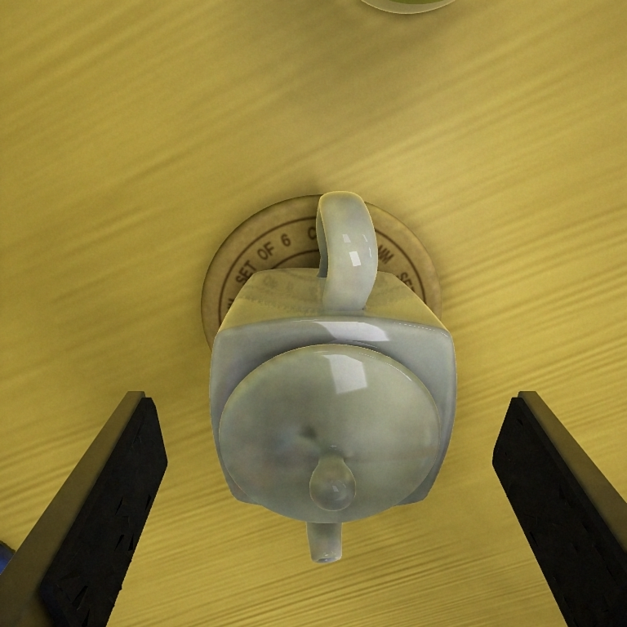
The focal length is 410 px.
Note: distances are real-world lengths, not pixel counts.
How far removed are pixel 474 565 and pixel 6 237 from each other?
0.285 metres

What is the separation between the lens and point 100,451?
0.083 m

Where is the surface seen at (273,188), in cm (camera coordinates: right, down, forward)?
(-1.5, -4.6, 15.1)

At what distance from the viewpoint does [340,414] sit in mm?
94

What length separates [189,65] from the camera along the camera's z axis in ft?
0.442

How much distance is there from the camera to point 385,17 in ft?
0.426

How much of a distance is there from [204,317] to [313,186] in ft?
0.220

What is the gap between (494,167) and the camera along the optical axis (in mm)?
148

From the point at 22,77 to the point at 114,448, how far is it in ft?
0.428

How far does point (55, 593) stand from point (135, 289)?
0.397 ft

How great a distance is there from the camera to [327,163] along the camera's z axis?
14.7cm

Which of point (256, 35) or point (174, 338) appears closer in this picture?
point (256, 35)

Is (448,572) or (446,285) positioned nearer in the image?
(446,285)

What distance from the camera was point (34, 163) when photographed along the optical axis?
14.7 centimetres

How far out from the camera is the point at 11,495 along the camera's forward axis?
0.211m

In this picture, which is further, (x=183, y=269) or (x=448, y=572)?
(x=448, y=572)

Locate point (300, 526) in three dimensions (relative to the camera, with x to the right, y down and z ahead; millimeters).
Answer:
(-7, 116, 222)
